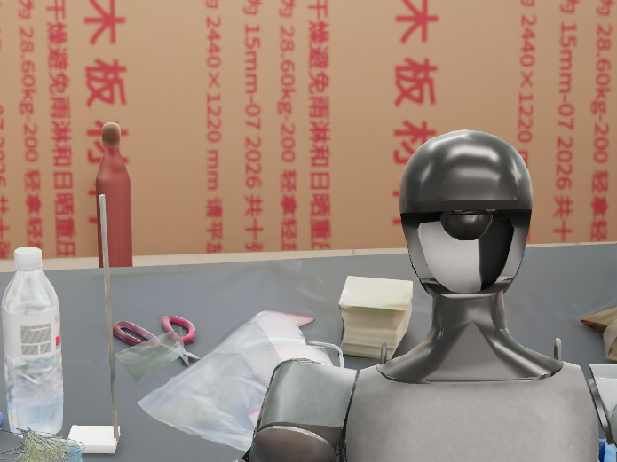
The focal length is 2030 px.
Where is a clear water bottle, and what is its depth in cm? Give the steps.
Pixel: (41, 338)
Opposite edges: (3, 353), (61, 350)
Size in pixels = sqrt((61 - 3)^2 + (353 - 350)^2) = 58 px
Real size ≈ 6.6 cm
Depth = focal length * real size / size in pixels = 2030 * 6.6 / 58 = 231.0 cm
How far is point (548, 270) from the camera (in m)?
2.91
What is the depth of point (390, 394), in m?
1.65
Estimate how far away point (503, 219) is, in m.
1.73
